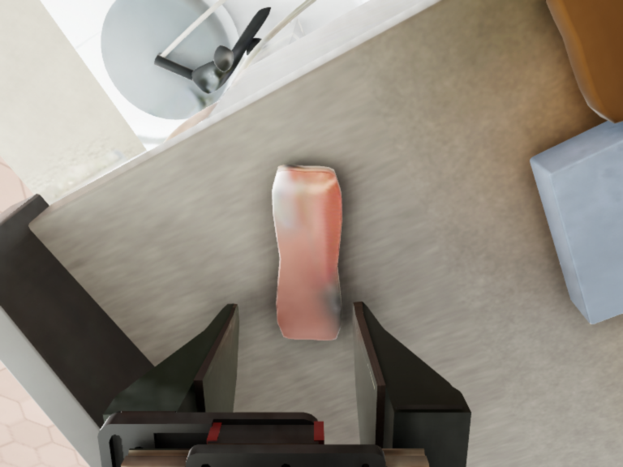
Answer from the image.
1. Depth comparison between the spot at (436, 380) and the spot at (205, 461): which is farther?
The spot at (436, 380) sits farther back.
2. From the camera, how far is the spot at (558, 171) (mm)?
The camera is 165 mm from the spot at (558, 171).
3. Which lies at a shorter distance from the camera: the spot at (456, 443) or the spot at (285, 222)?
The spot at (456, 443) is nearer the lens.
